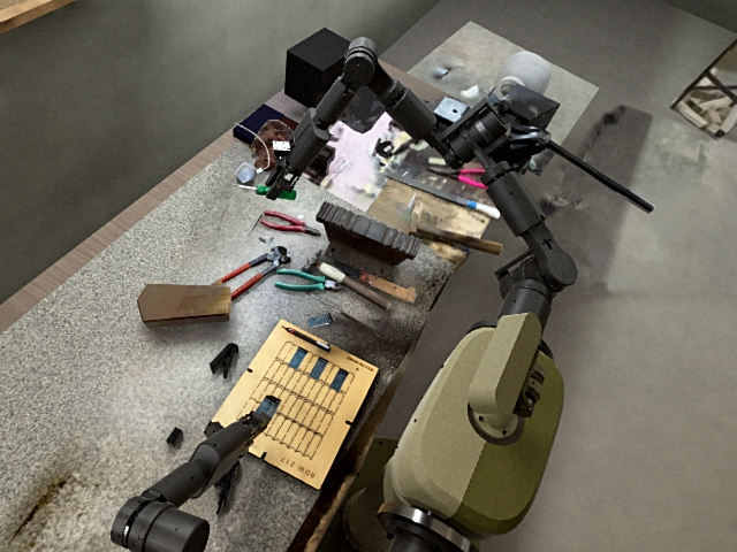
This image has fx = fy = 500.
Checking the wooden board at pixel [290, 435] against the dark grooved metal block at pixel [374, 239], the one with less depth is the wooden board.
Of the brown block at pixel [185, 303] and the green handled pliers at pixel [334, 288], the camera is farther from the green handled pliers.
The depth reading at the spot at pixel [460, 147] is 1.05 metres.
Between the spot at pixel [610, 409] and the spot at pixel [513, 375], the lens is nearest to the spot at pixel [513, 375].
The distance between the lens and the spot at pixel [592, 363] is 2.48 metres.
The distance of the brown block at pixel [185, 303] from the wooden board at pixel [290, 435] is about 0.36 metres.
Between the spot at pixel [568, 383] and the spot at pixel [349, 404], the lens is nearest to the spot at pixel [349, 404].
